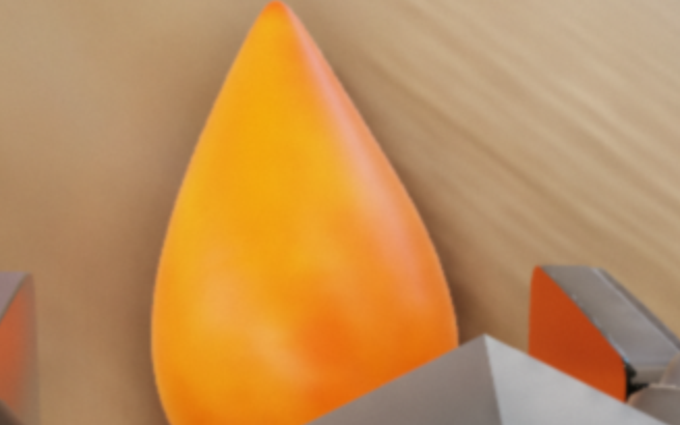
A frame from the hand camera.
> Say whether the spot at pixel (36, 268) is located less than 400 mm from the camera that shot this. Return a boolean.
True
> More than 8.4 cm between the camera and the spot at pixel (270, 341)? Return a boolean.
True
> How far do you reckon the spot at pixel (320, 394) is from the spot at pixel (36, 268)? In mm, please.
It's about 54 mm.
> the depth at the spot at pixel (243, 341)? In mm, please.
The depth is 184 mm.
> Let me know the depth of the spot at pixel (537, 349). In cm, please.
Looks like 16.5 cm.
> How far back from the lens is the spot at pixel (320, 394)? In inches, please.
Looks like 7.2 in.
